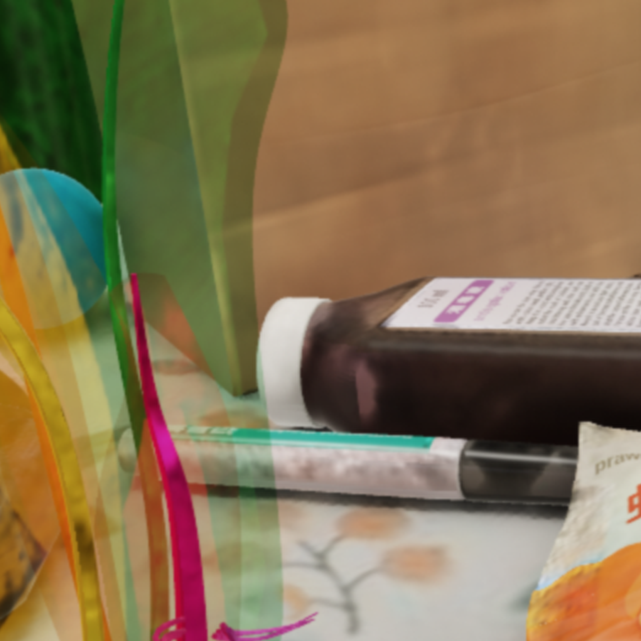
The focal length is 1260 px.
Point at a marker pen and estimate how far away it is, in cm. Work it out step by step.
Position in the image: (304, 459)
Endpoints: (366, 493), (368, 433)
Size in the image = sqrt((368 - 366)**2 + (493 - 433)**2) = 60 px
Actual size ~ 1.6 cm
Depth = focal length * actual size / size in the image = 1260 * 1.6 / 60 = 33.6 cm
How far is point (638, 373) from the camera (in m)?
0.307
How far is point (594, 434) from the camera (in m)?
0.305
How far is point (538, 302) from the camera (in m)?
0.343
